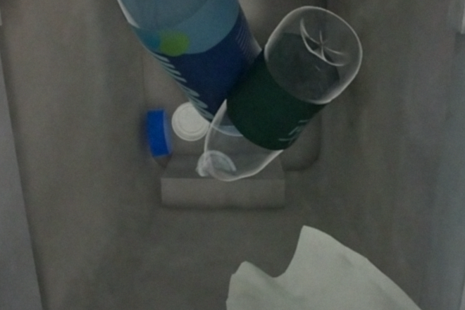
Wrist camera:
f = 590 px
Set the gripper width for the clear plastic bottle located at (315, 56): how wide is it in centimetres? Digits only.
5.3
Pick the farther one: the clear plastic bottle located at (315, 56) or the blue bottle cap located at (160, 121).
blue bottle cap
